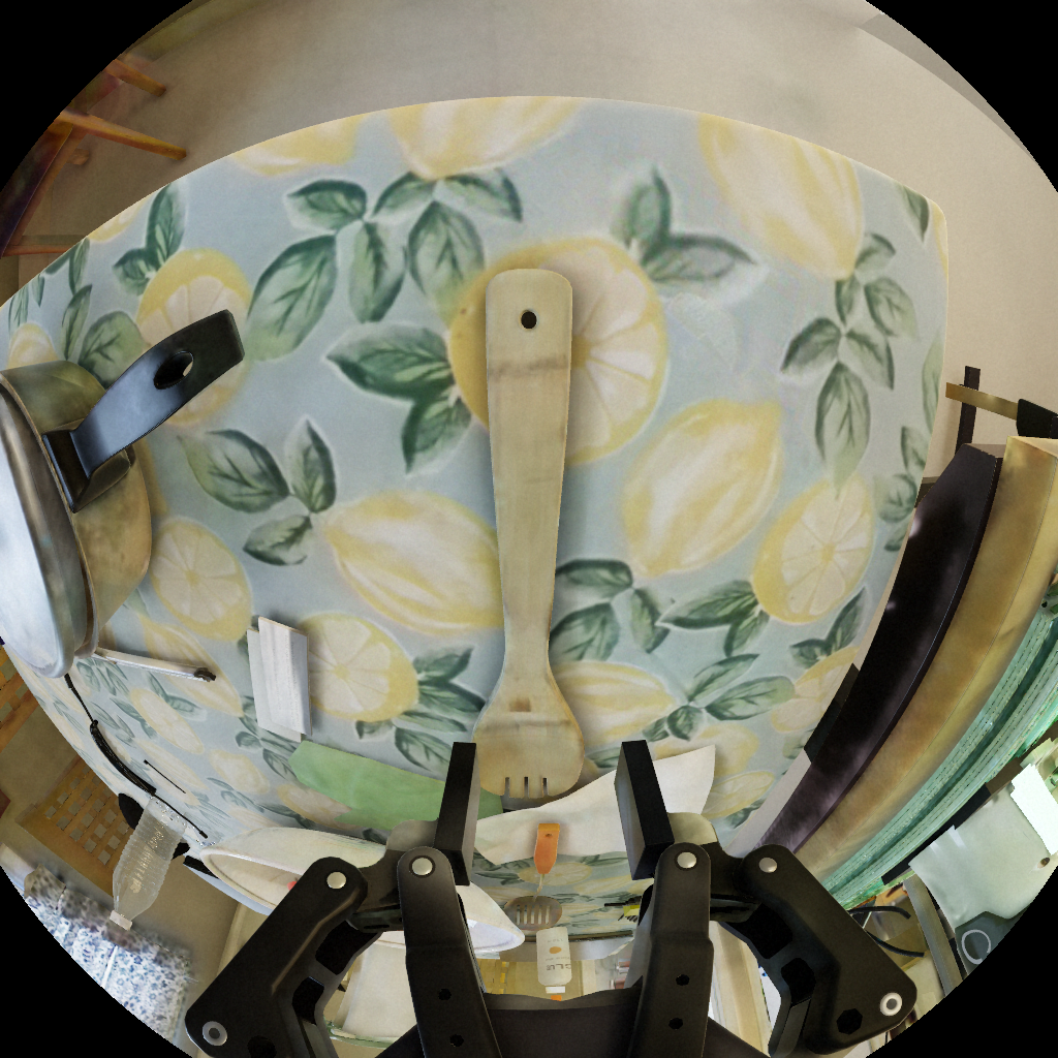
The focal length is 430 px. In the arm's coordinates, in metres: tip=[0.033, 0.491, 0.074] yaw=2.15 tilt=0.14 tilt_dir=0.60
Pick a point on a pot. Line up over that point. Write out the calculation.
Pot: pixel (103, 506)
Where the gripper would land: (542, 630)
Error right in the image: about -0.190 m
Error up in the image: about 0.070 m
Image right, in the arm's axes = (cos(yaw), sin(yaw)) = (cos(2.15), sin(2.15)) = (-0.547, 0.837)
Image up, in the arm's axes = (-sin(yaw), cos(yaw)) = (-0.837, -0.547)
Move = error right * image right + error up * image up = -0.190 * (-0.547, 0.837) + 0.070 * (-0.837, -0.547) = (0.045, -0.197) m
Goal = tip + move = (0.033, 0.491) + (0.045, -0.197) = (0.078, 0.294) m
Distance to move = sqrt(0.045^2 + (-0.197)^2) = 0.202 m
Lined up before the move (within 0.02 m)? 0.202 >= 0.02, so no
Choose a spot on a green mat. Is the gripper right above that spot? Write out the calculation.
Green mat: pixel (377, 803)
Where the gripper would land: (542, 630)
Error right in the image: about -0.118 m
Error up in the image: about -0.182 m
Image right, in the arm's axes = (cos(yaw), sin(yaw)) = (cos(2.15), sin(2.15)) = (-0.547, 0.837)
Image up, in the arm's axes = (-sin(yaw), cos(yaw)) = (-0.837, -0.547)
Move = error right * image right + error up * image up = -0.118 * (-0.547, 0.837) + (-0.182) * (-0.837, -0.547) = (0.217, 0.001) m
Goal = tip + move = (0.033, 0.491) + (0.217, 0.001) = (0.250, 0.492) m
Distance to move = sqrt(0.217^2 + 0.001^2) = 0.217 m
Lined up (within 0.02 m)? 0.217 >= 0.02, so no
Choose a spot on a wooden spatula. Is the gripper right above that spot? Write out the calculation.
Wooden spatula: pixel (521, 404)
Where the gripper would land: (542, 630)
Error right in the image: about -0.008 m
Error up in the image: about 0.091 m
Image right, in the arm's axes = (cos(yaw), sin(yaw)) = (cos(2.15), sin(2.15)) = (-0.547, 0.837)
Image up, in the arm's axes = (-sin(yaw), cos(yaw)) = (-0.837, -0.547)
Move = error right * image right + error up * image up = -0.008 * (-0.547, 0.837) + 0.091 * (-0.837, -0.547) = (-0.072, -0.056) m
Goal = tip + move = (0.033, 0.491) + (-0.072, -0.056) = (-0.039, 0.435) m
Distance to move = sqrt((-0.072)^2 + (-0.056)^2) = 0.091 m
Lined up (within 0.02 m)? 0.091 >= 0.02, so no
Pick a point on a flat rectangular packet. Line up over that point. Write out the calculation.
Flat rectangular packet: pixel (281, 683)
Where the gripper would land: (542, 630)
Error right in the image: about -0.142 m
Error up in the image: about -0.049 m
Image right, in the arm's axes = (cos(yaw), sin(yaw)) = (cos(2.15), sin(2.15)) = (-0.547, 0.837)
Image up, in the arm's axes = (-sin(yaw), cos(yaw)) = (-0.837, -0.547)
Move = error right * image right + error up * image up = -0.142 * (-0.547, 0.837) + (-0.049) * (-0.837, -0.547) = (0.119, -0.092) m
Goal = tip + move = (0.033, 0.491) + (0.119, -0.092) = (0.152, 0.399) m
Distance to move = sqrt(0.119^2 + (-0.092)^2) = 0.150 m
Lined up before the move (within 0.02 m)? 0.150 >= 0.02, so no
